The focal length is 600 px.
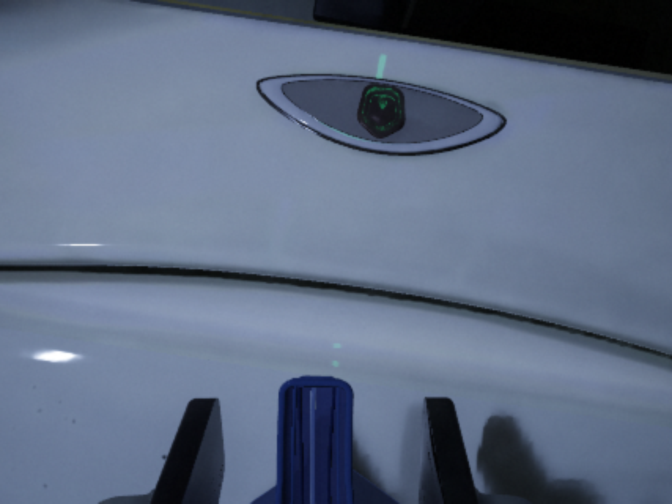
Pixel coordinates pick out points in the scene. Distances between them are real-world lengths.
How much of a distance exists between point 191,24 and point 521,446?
208 millimetres

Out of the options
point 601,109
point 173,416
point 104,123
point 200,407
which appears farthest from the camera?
point 601,109

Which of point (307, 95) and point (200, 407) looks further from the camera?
point (307, 95)

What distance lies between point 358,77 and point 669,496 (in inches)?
7.34

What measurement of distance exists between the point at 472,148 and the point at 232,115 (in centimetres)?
9.3

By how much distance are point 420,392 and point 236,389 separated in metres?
0.061

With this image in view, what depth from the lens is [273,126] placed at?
0.751 ft

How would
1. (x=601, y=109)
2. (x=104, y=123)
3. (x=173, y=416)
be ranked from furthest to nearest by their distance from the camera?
(x=601, y=109)
(x=104, y=123)
(x=173, y=416)

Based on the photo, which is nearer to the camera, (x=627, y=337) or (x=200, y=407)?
(x=200, y=407)

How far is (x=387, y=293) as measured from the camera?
221 mm

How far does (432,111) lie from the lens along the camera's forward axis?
0.236 m

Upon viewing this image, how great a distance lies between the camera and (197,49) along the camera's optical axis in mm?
245

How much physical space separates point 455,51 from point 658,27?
102.1 centimetres

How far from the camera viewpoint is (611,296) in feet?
0.675

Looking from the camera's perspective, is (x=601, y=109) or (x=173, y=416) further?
(x=601, y=109)

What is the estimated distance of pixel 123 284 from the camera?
214 millimetres

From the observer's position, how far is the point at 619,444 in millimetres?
198

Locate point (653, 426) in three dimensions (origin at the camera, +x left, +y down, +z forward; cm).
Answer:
(-10.6, 5.8, 20.0)

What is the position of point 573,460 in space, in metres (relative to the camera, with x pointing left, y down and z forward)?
(-0.078, 0.068, 0.197)

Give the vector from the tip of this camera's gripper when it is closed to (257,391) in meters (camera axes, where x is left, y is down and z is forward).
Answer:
(0.022, 0.005, 0.054)

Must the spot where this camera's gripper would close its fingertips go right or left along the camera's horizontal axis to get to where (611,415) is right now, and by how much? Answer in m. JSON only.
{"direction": "right", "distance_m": 0.095}

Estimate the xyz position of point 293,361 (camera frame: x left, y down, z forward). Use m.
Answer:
(0.014, 0.036, 0.201)

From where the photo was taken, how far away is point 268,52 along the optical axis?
0.247 metres

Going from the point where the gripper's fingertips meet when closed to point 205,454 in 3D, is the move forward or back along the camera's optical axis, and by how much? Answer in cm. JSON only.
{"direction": "back", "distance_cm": 1.8}

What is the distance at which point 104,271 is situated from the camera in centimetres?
21.6

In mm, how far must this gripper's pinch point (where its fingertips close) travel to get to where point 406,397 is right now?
62
